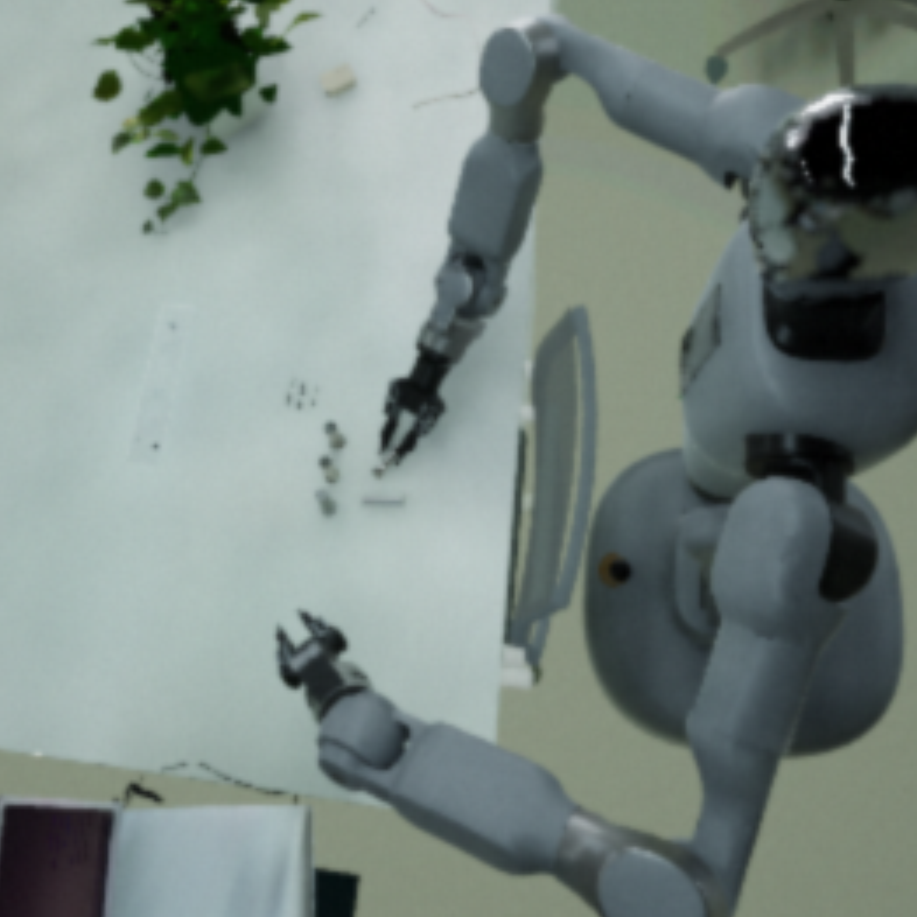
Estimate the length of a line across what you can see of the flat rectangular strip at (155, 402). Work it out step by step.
Actual span ≈ 29.0 cm
Endpoints: (142, 465), (177, 304)
Span in the image = √((177 − 142)² + (465 − 304)²) = 165 px
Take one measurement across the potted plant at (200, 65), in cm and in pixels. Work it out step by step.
Actual span ≈ 29.2 cm
Endpoints: (136, 20), (265, 111)
Span in the image = √((265 − 136)² + (111 − 20)²) = 158 px
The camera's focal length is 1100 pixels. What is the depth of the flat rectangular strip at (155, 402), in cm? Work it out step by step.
Depth = focal length × actual span ÷ span in the image = 1100 × 29.0 ÷ 165 = 193.3 cm
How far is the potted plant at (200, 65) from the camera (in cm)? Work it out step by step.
Depth = focal length × actual span ÷ span in the image = 1100 × 29.2 ÷ 158 = 203.3 cm
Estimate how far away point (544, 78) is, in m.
1.373
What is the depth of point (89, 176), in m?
2.068
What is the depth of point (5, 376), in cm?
190.3
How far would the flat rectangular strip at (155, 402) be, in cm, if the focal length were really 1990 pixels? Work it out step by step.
Depth = focal length × actual span ÷ span in the image = 1990 × 29.0 ÷ 165 = 349.8 cm
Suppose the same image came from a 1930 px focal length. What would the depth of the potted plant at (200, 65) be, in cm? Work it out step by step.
Depth = focal length × actual span ÷ span in the image = 1930 × 29.2 ÷ 158 = 356.7 cm
